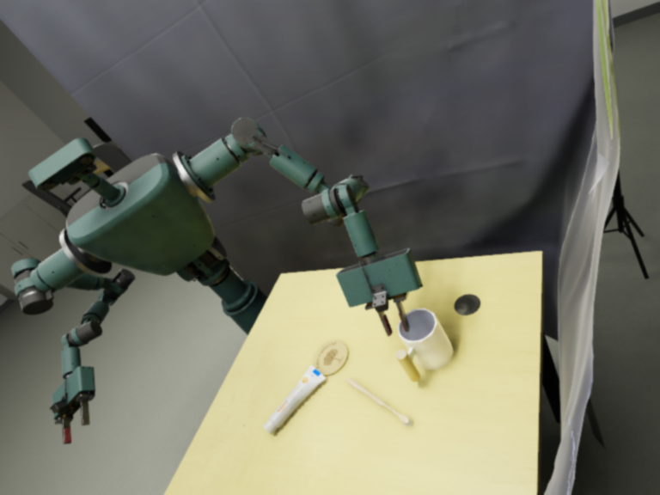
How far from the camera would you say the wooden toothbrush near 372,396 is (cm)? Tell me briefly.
Somewhere near 85.9 centimeters.
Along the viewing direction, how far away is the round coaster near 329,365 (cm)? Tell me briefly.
Roughly 98.6 centimeters from the viewpoint.
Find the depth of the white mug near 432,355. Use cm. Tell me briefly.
Roughly 81.4 centimeters.
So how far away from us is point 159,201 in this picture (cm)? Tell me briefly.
Roughly 106.4 centimeters.
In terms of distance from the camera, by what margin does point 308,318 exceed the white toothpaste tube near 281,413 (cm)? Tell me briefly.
22.9 centimeters.
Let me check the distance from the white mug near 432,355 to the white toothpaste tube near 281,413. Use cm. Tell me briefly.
About 37.3 centimeters.
